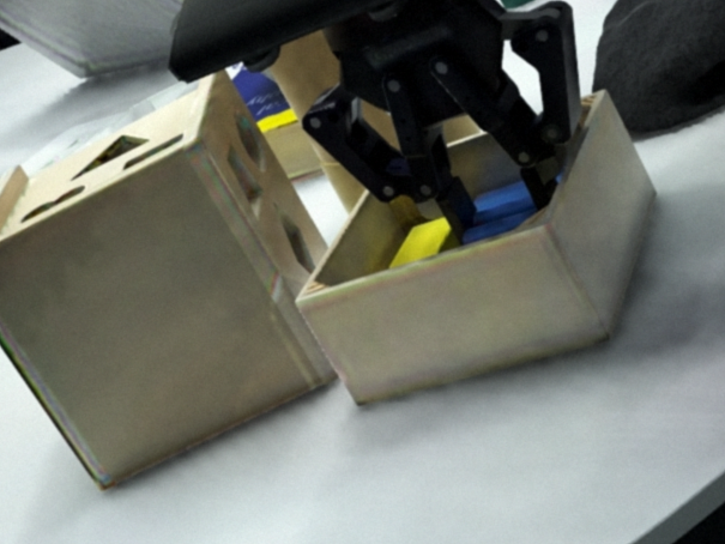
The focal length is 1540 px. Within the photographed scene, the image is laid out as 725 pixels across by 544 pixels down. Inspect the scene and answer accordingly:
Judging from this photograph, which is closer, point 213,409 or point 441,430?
point 441,430

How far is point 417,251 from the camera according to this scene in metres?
0.77

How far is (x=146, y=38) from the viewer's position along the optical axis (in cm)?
163.3

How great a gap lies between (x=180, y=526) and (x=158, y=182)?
16.0 cm

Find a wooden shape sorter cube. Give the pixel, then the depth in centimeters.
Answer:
[134,292], 74.4 centimeters

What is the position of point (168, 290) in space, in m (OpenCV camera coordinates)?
(-0.094, 0.009, 0.744)

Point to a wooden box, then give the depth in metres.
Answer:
(405,346), 0.699 metres

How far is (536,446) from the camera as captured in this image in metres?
0.62

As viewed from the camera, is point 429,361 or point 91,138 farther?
point 91,138

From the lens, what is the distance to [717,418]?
574mm

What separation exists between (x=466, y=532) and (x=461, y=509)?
0.055 ft

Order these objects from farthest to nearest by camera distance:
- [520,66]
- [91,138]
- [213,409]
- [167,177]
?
[91,138] → [520,66] → [213,409] → [167,177]

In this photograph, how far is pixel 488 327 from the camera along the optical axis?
67.9 centimetres

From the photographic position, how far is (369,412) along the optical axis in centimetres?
71.7

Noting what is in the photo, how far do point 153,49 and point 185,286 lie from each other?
0.95 meters

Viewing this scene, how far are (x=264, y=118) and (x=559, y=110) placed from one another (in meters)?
0.43

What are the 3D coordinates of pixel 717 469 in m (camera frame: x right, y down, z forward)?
(0.125, 0.070, 0.548)

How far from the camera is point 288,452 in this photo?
0.72 meters

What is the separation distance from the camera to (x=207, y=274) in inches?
29.18
